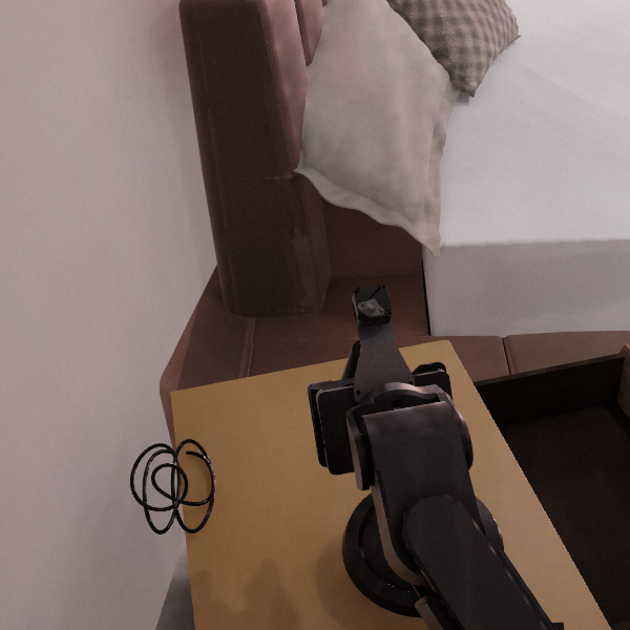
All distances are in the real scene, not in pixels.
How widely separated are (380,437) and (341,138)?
966mm

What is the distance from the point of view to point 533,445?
4.116 ft

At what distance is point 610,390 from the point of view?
1.296 metres

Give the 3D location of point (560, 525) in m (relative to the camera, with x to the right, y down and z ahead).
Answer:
(0.323, 0.277, 1.134)

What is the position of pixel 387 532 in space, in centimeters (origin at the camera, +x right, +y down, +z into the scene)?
(4.5, 13.5, 53.4)

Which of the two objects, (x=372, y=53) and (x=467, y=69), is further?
(x=467, y=69)

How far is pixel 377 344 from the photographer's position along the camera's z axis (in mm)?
643

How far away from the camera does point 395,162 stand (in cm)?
143.7

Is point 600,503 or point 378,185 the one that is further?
point 378,185

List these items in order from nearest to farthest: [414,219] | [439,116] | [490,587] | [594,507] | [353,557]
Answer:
[490,587], [353,557], [594,507], [414,219], [439,116]

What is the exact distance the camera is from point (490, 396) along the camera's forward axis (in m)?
1.253

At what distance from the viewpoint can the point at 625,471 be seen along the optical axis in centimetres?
120.0

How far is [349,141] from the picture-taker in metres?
1.437

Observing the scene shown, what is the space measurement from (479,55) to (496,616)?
1529mm

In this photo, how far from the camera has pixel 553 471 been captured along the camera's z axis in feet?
3.971

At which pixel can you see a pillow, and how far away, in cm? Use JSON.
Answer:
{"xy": [395, 161], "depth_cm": 143.8}

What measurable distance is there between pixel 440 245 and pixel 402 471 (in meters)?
0.882

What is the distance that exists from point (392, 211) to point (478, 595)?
0.952 metres
